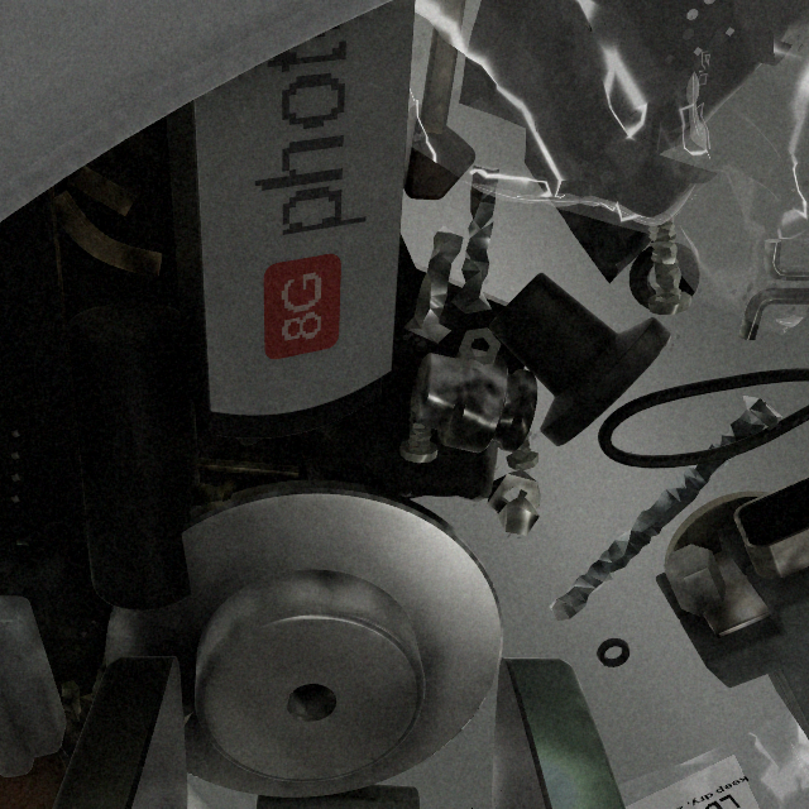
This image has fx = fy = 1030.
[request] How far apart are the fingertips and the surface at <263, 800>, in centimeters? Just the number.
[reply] 2.4
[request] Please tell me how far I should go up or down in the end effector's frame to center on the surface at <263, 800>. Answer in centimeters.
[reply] down 1.9
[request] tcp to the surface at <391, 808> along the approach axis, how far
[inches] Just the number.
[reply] 0.5
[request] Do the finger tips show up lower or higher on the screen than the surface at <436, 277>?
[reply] lower
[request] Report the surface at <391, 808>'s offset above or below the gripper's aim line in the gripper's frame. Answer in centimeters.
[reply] down 2.1
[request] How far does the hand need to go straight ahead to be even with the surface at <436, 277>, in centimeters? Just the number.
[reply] 0.8
